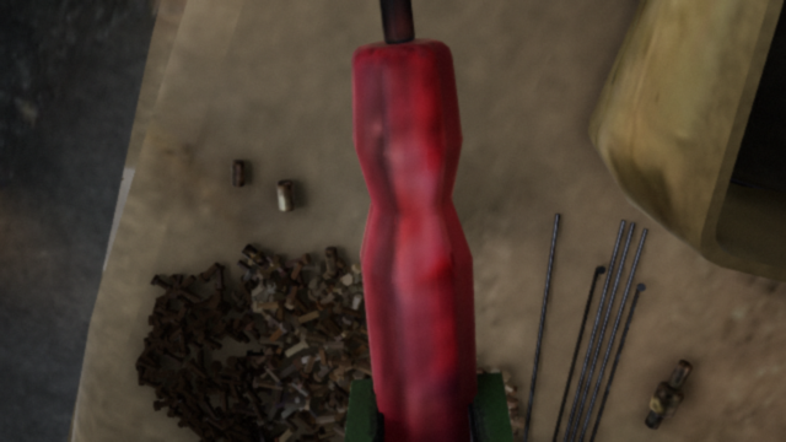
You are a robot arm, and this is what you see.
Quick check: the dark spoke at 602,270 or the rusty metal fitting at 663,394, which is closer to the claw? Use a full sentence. Among the dark spoke at 602,270 and the rusty metal fitting at 663,394, the end effector's fingertips are closer to the dark spoke.
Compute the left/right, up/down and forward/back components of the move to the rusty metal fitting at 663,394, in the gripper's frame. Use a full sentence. The TCP reaches the rusty metal fitting at 663,394 after a tool-frame translation of 12.0 cm to the right, 9.2 cm down and 13.8 cm forward.
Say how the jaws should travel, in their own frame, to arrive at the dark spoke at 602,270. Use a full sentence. The hand-frame displacement from the fingertips to the dark spoke at 602,270 is 8.5 cm to the right, 2.8 cm down and 14.4 cm forward.
